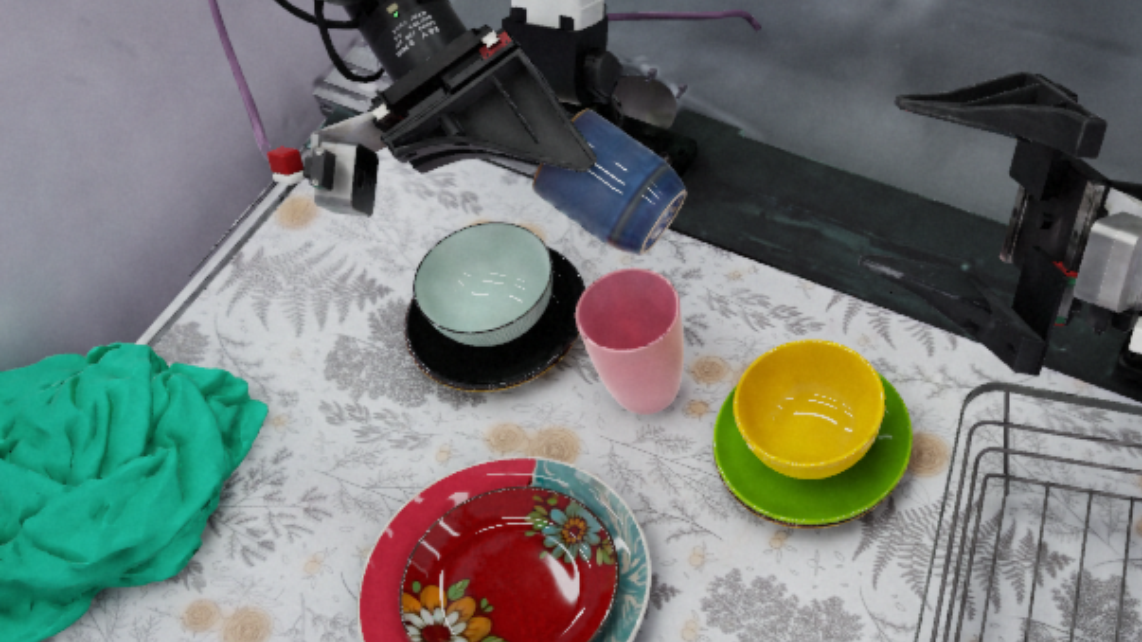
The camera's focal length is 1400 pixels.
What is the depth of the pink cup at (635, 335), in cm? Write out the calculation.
Physical span ≈ 11.8 cm
Edge pixels: (614, 271), (661, 410)
Span in pixels = √((661 - 614)² + (410 - 271)²) = 147 px
Distance from the camera = focal length × physical span / span in pixels = 1400 × 11.8 / 147 = 112.4 cm
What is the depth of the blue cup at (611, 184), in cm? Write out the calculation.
Physical span ≈ 6.4 cm
Edge pixels: (581, 227), (641, 143)
Span in pixels = √((641 - 581)² + (227 - 143)²) = 103 px
Distance from the camera = focal length × physical span / span in pixels = 1400 × 6.4 / 103 = 87.0 cm
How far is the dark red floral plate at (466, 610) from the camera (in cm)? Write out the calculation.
Physical span ≈ 16.2 cm
Edge pixels: (400, 588), (619, 588)
Span in pixels = 619 - 400 = 219 px
Distance from the camera = focal length × physical span / span in pixels = 1400 × 16.2 / 219 = 103.6 cm
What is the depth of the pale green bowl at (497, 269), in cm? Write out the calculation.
Physical span ≈ 11.7 cm
Edge pixels: (412, 284), (552, 284)
Span in pixels = 552 - 412 = 140 px
Distance from the camera = focal length × physical span / span in pixels = 1400 × 11.7 / 140 = 117.0 cm
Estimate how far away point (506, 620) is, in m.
1.014
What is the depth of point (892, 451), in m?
1.060
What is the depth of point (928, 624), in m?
1.002
